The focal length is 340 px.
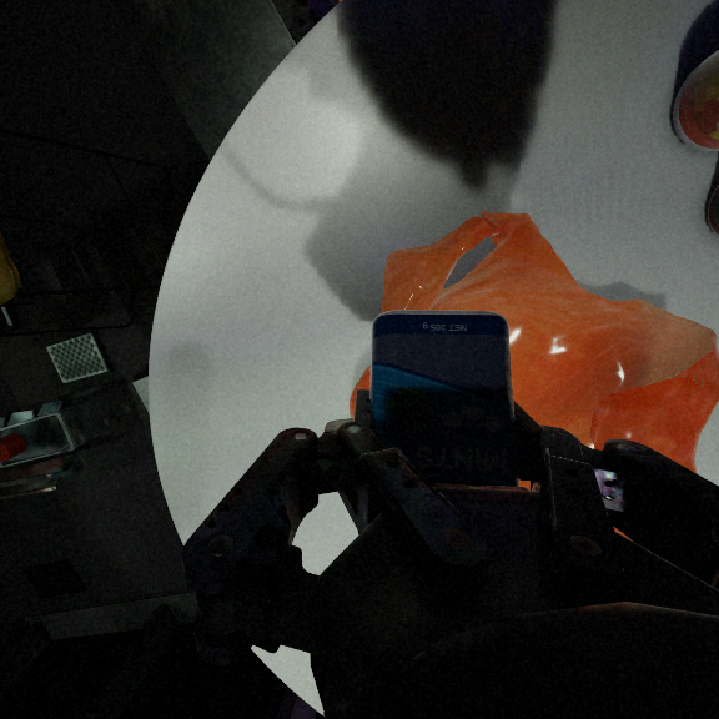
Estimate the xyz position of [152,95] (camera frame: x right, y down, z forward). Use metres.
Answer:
(-0.771, -0.982, 1.238)

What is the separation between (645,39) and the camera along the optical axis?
8.64 inches

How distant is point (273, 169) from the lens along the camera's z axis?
28.0 centimetres

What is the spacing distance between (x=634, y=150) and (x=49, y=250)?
2.03m

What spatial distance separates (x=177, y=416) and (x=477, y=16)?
427 millimetres

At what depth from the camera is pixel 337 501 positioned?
35.8cm

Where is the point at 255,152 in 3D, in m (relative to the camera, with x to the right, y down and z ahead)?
(-0.087, -0.172, 0.280)

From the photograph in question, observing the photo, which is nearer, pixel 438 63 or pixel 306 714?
pixel 438 63

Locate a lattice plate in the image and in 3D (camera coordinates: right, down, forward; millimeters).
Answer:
(83, 356), at (-1304, -15, 1554)

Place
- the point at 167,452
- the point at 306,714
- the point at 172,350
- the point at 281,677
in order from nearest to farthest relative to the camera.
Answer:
1. the point at 172,350
2. the point at 167,452
3. the point at 281,677
4. the point at 306,714

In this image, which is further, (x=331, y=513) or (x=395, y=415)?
(x=331, y=513)

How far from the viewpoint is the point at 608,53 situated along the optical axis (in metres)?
0.22

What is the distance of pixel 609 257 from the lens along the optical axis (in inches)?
10.02

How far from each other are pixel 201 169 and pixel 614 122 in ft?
4.67

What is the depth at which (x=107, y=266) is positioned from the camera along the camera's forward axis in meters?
1.45

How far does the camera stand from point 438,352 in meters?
0.14

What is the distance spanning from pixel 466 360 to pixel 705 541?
0.264ft

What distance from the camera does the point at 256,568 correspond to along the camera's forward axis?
0.236 feet
